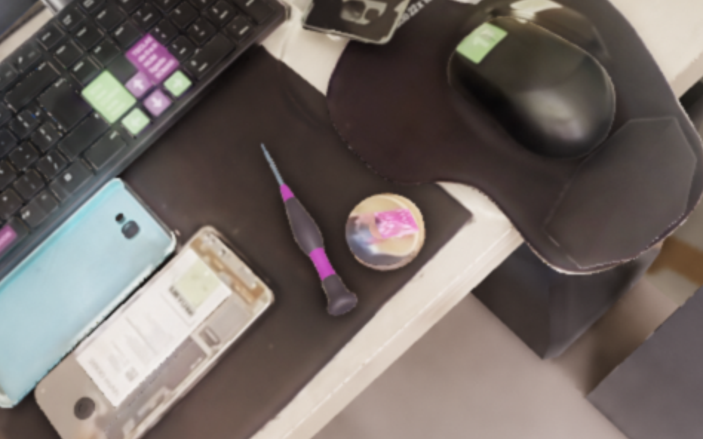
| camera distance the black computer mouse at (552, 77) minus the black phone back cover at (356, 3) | -70 mm. |
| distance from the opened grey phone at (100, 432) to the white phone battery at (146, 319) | 67 mm. |
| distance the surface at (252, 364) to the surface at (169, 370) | 48 mm. |
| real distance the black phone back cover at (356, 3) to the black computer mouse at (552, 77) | 143 mm. |
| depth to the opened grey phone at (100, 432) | 346 mm. |
